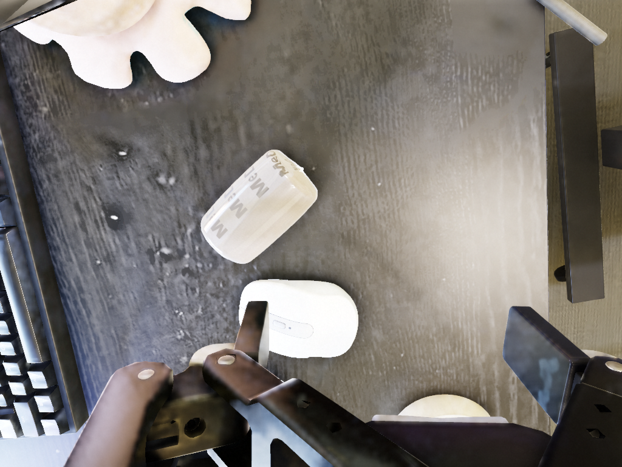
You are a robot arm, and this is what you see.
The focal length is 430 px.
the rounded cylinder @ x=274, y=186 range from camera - 29.0 centimetres
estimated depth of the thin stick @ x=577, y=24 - 28.9 centimetres
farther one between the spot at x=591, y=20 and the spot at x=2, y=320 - the spot at x=591, y=20
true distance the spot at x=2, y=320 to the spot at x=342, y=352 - 27.7 centimetres
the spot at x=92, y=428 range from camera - 8.5 centimetres
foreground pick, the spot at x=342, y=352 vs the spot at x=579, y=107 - the spot at x=342, y=352
